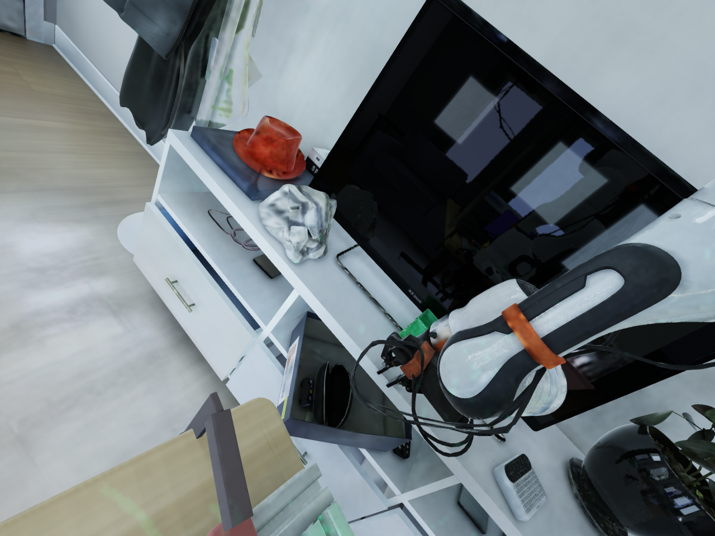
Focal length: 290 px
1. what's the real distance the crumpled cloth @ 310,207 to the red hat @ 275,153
26.7 cm.
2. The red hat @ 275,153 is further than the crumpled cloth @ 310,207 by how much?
13.9 cm.
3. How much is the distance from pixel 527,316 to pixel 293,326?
67.7 cm.
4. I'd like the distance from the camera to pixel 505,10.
75.5 cm.
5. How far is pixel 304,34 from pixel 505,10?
64.9 cm.
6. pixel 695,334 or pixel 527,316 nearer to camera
Pixel 527,316.
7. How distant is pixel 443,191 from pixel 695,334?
58.3 cm.
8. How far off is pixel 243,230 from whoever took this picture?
100.7 cm.
